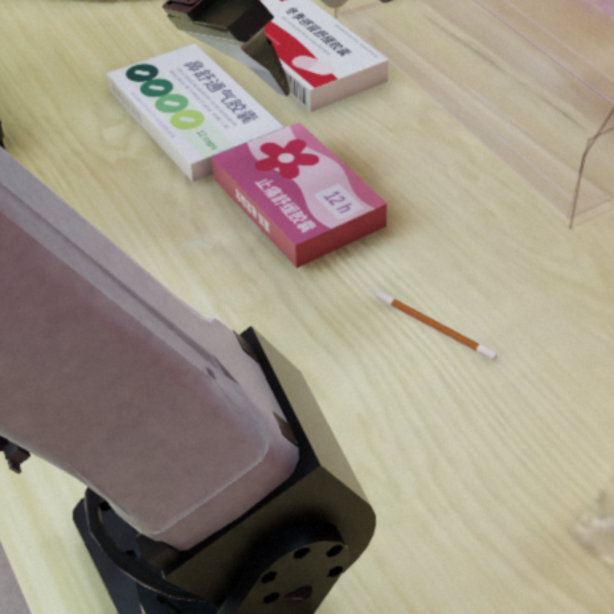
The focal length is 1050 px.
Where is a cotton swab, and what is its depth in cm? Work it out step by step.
Location: (451, 332)
Opposite edges: (366, 288), (505, 362)
Size in the image = √((505 − 366)² + (362 − 288)²) = 157 px
True size ≈ 9.7 cm
Distance from the camera = focal length × true size / size in the image = 1050 × 9.7 / 157 = 64.9 cm
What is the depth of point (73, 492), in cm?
52.0
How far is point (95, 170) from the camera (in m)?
0.705
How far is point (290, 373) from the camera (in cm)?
38.3
